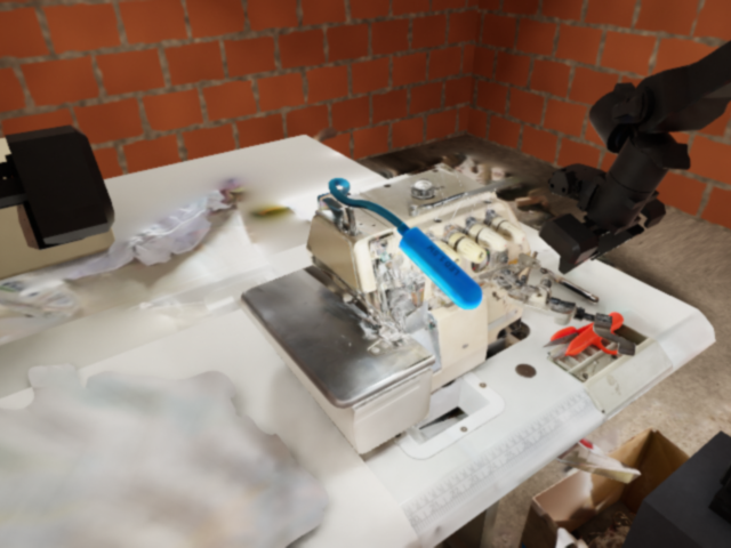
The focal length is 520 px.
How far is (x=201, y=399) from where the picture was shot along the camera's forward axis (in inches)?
22.44

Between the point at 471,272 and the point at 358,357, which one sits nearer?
the point at 358,357

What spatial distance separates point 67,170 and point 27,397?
0.432 metres

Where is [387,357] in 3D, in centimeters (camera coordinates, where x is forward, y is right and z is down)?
(50.4, 2.2, 8.1)

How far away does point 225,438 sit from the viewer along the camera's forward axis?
1.688 feet

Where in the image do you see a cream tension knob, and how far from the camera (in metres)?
(476, 257), 0.501 metres

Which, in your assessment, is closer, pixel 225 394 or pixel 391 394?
pixel 391 394

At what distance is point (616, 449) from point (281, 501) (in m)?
0.955

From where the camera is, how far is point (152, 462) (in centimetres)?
49.8

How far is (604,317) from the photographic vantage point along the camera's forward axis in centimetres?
53.5

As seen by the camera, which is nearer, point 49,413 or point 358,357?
point 358,357

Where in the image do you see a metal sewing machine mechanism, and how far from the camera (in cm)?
[538,301], 54.1 cm

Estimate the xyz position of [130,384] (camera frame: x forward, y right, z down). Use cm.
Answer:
(59.1, -26.5, 12.5)

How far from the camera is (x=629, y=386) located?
0.617m

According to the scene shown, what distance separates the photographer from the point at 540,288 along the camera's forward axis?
53.4 cm

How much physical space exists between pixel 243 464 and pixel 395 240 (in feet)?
0.840

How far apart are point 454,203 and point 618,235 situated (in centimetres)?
29.7

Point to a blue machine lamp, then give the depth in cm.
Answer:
(454, 281), 40.8 cm

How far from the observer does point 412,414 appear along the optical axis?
52.4 cm

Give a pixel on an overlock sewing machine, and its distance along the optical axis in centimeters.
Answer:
(319, 329), 54.2 centimeters

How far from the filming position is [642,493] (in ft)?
4.179

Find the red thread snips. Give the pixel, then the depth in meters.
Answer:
(586, 331), 0.654 meters
